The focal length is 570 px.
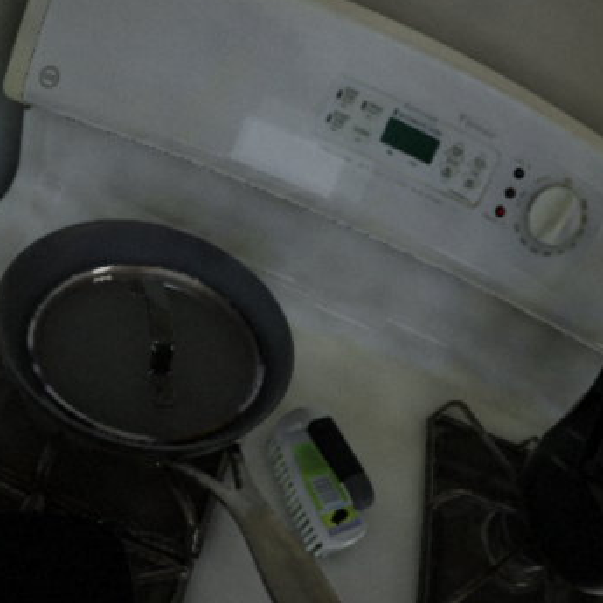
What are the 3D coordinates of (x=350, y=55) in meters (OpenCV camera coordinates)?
(0.041, -0.187, 0.407)

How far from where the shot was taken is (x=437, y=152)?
0.433 m

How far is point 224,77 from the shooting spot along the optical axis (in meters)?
0.416

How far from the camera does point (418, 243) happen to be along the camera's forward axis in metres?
0.461

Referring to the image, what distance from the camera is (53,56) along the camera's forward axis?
40.8cm

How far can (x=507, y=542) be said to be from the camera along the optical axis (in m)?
0.443

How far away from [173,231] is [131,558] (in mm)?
251

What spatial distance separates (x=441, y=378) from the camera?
0.574m

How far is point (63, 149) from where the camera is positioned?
499mm

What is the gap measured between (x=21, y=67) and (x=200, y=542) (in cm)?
39.9

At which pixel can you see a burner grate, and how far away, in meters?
(495, 567), 0.386 meters

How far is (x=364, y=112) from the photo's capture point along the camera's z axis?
16.67 inches

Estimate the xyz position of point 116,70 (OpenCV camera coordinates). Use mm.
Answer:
(-143, -186, 414)

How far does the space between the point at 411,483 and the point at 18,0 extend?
54.9 centimetres
